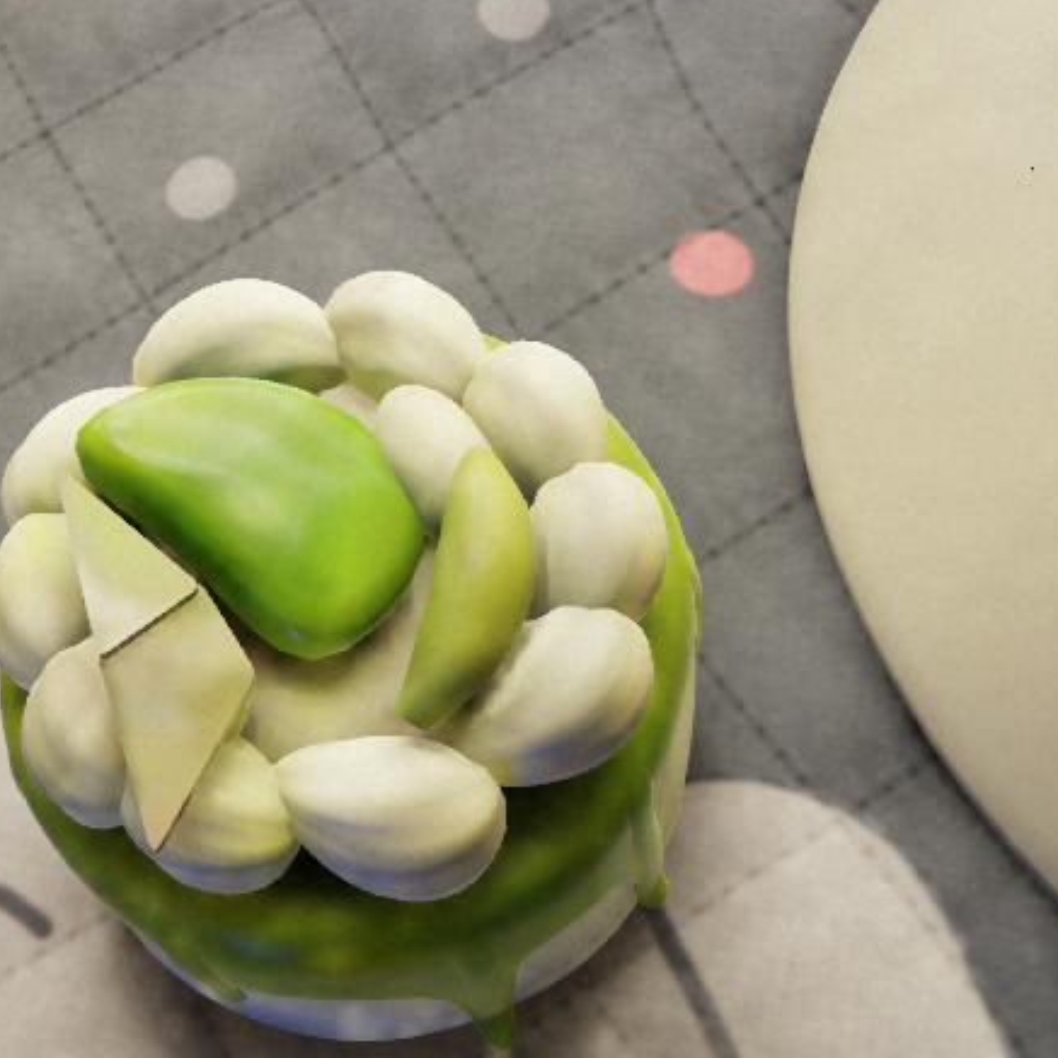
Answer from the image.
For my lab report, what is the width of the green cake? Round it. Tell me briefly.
Somewhere near 7 centimetres.
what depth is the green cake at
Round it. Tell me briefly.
Maybe 14 centimetres.
